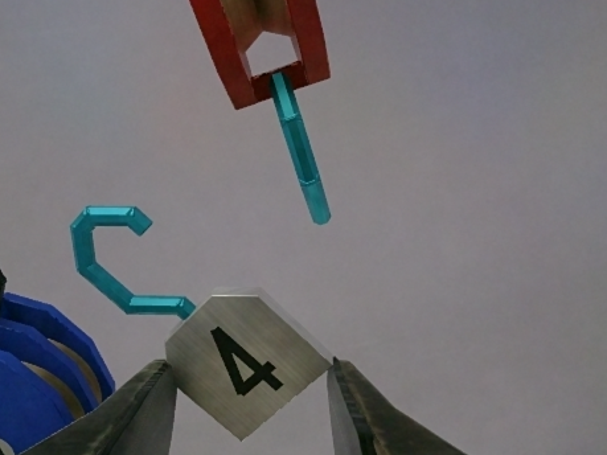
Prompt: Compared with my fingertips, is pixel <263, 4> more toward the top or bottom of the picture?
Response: top

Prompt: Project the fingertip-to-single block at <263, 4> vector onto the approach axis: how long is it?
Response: 1.0 inches

